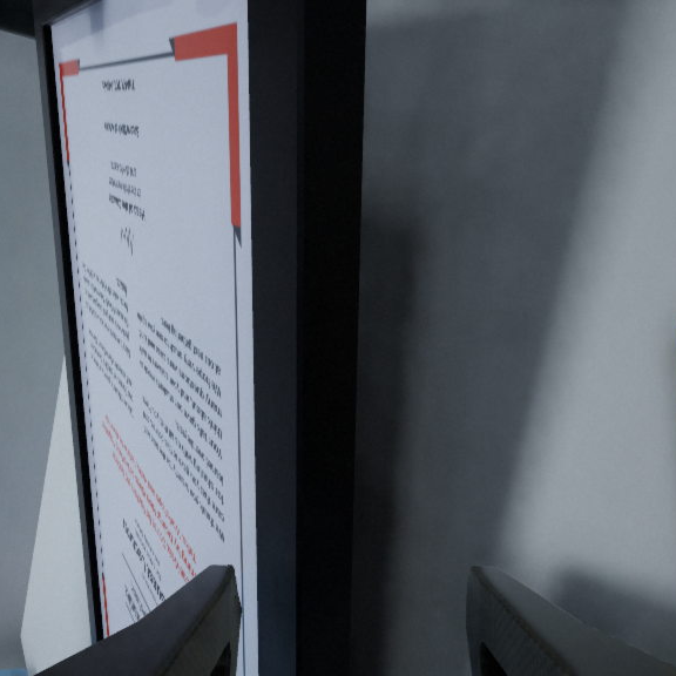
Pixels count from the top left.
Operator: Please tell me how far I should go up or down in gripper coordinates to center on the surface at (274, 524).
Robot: up 1.1 cm
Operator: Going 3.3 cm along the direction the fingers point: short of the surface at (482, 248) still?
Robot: yes
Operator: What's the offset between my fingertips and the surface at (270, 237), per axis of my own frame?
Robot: left 1.4 cm; up 6.5 cm; forward 0.8 cm
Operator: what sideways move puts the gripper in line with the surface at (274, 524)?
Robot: left 1.5 cm
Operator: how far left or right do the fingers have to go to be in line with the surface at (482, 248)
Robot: right 3.2 cm
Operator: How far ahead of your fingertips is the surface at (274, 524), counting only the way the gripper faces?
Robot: roughly 0.6 cm
